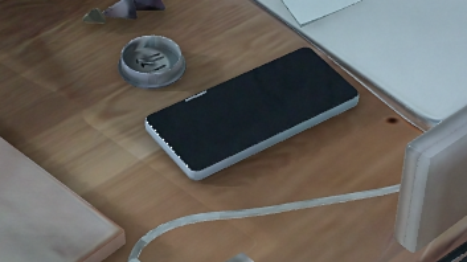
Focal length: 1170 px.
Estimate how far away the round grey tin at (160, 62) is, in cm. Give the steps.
Physical span ≈ 5.7 cm
Edges: (119, 62), (184, 62)
Span in the image = 184 − 119 = 65 px
Distance from the camera = focal length × physical span ÷ span in the image = 1170 × 5.7 ÷ 65 = 102.6 cm
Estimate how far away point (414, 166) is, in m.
0.735
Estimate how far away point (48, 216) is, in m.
0.884
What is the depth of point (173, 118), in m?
0.961
